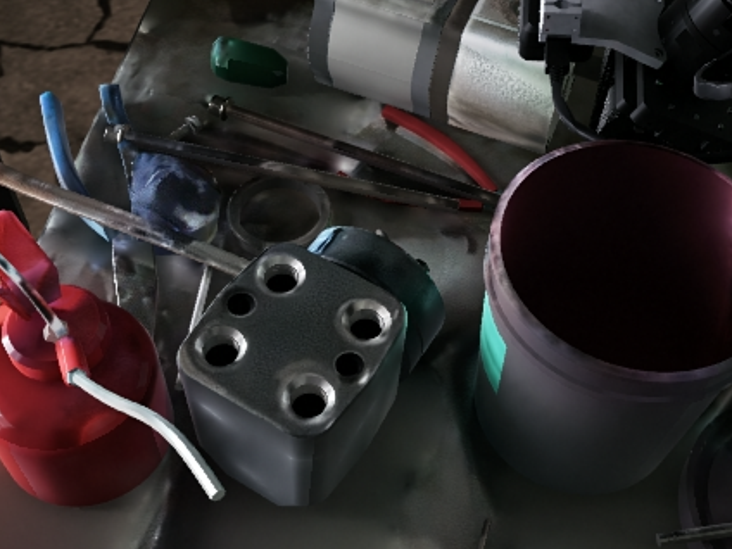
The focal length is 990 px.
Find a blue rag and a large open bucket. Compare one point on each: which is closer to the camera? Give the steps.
Blue rag: pixel (192, 197), depth ≈ 59.0 cm
Large open bucket: pixel (658, 265), depth ≈ 51.6 cm
Compare the depths: 51.6 < 59.0
Answer: large open bucket
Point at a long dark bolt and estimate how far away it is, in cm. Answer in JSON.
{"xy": [225, 107], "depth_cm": 64.5}
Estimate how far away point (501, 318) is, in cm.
42.9
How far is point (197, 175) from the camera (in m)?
0.60
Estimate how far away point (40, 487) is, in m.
0.48
